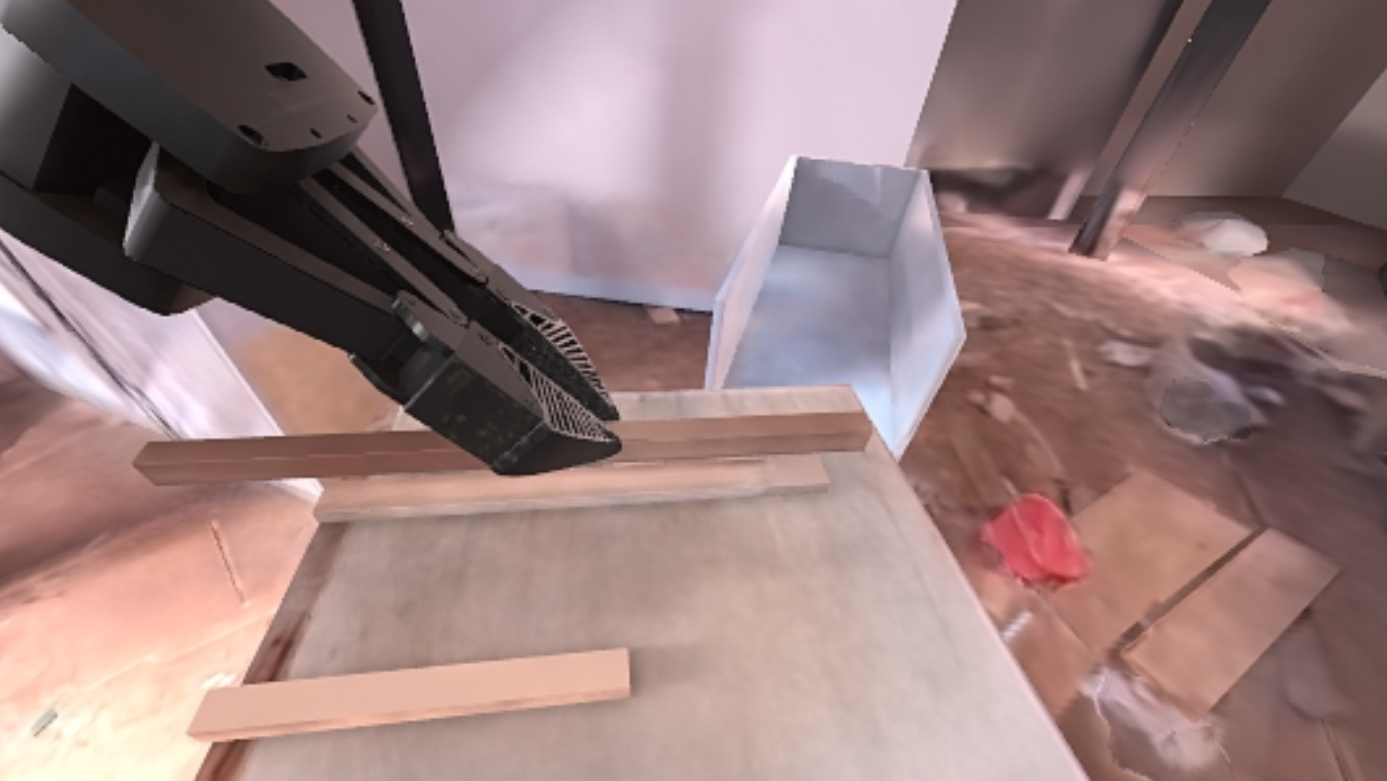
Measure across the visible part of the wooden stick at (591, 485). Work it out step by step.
True size ≈ 32.2 cm
Endpoints: (316, 502), (825, 472)
Size in the image = √((825 - 316)² + (502 - 472)²) = 510 px
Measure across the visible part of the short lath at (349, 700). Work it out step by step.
True size ≈ 18.8 cm
Endpoints: (193, 717), (629, 670)
Size in the image = √((629 - 193)² + (717 - 670)²) = 439 px
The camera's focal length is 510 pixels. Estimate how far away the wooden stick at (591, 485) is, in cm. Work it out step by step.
Depth = focal length × true size / size in the image = 510 × 32.2 / 510 = 32.2 cm
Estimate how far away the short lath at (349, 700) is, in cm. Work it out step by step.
Depth = focal length × true size / size in the image = 510 × 18.8 / 439 = 21.8 cm
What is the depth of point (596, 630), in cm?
26.6
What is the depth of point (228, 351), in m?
1.035
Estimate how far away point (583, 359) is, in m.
0.218
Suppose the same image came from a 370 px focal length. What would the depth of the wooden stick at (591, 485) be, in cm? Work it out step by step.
Depth = focal length × true size / size in the image = 370 × 32.2 / 510 = 23.4 cm
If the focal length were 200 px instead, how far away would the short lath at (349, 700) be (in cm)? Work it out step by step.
Depth = focal length × true size / size in the image = 200 × 18.8 / 439 = 8.6 cm
